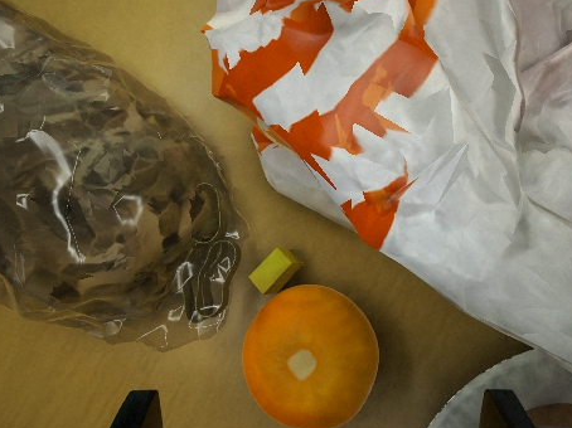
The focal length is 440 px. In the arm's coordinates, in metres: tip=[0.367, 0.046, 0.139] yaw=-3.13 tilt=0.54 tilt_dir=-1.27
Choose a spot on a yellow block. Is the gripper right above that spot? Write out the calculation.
Yellow block: at (287, 267)
Where the gripper would land: (346, 341)
Gap right in the image: about -0.037 m
Gap up in the image: about 0.038 m
Image right, in the arm's axes = (cos(yaw), sin(yaw)) = (cos(-3.13), sin(-3.13)) = (-1.000, -0.012)
Image up, in the arm's axes = (-sin(yaw), cos(yaw)) = (0.012, -1.000)
Move = gap right * image right + gap up * image up = -0.037 * (-1.000, -0.012) + 0.038 * (0.012, -1.000) = (0.037, -0.038) m
Target = tip + move = (0.367, 0.046) + (0.037, -0.038) = (0.404, 0.008) m
Distance to move = sqrt(0.037^2 + (-0.038)^2) = 0.053 m
Lined up (within 0.02 m)? 0.053 >= 0.02, so no
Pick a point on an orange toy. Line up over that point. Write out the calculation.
Orange toy: at (313, 383)
Where the gripper would land: (346, 341)
Gap right in the image: about -0.016 m
Gap up in the image: about -0.020 m
Image right, in the arm's axes = (cos(yaw), sin(yaw)) = (cos(-3.13), sin(-3.13)) = (-1.000, -0.012)
Image up, in the arm's axes = (-sin(yaw), cos(yaw)) = (0.012, -1.000)
Move = gap right * image right + gap up * image up = -0.016 * (-1.000, -0.012) + (-0.020) * (0.012, -1.000) = (0.016, 0.020) m
Target = tip + move = (0.367, 0.046) + (0.016, 0.020) = (0.383, 0.066) m
Distance to move = sqrt(0.016^2 + 0.020^2) = 0.026 m
Lined up before moving (within 0.02 m)? 0.026 >= 0.02, so no
